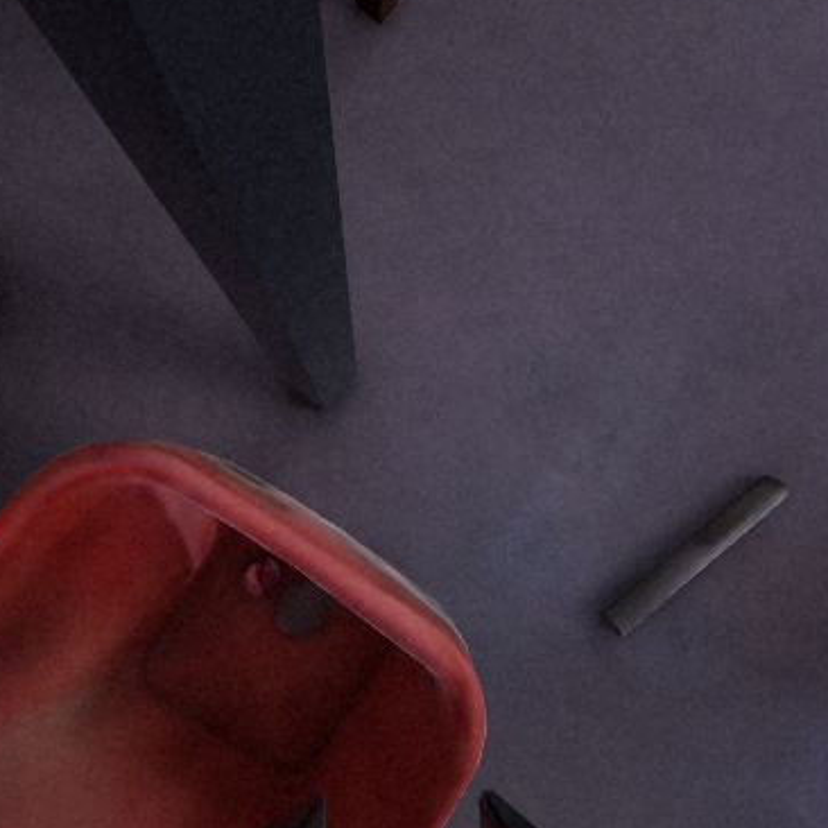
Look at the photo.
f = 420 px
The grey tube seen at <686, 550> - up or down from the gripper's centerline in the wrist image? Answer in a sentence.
Move up in the image.
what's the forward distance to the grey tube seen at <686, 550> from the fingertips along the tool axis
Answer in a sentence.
I'd say 234 millimetres.
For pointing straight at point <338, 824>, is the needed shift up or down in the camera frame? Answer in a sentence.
Go down to aim at point <338, 824>.
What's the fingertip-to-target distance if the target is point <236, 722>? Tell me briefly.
About 237 millimetres from point <236, 722>.
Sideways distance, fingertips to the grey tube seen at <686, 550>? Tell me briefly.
Approximately 236 millimetres to the right.
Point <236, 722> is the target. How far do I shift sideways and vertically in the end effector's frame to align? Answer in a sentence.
The gripper should go 130 millimetres to the left and 67 millimetres down.
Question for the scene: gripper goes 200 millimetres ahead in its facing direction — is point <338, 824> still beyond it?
No
